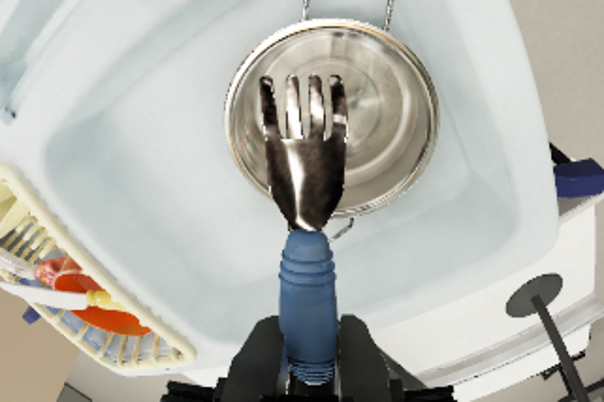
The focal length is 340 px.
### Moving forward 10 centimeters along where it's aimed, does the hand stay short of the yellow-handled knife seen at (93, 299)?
nope

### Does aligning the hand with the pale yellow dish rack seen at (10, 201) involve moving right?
nope

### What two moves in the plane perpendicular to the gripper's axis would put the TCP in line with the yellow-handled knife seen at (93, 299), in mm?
It's 169 millimeters left and 50 millimeters down.

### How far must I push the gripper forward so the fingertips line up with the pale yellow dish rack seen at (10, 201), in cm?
About 4.4 centimeters, forward only.

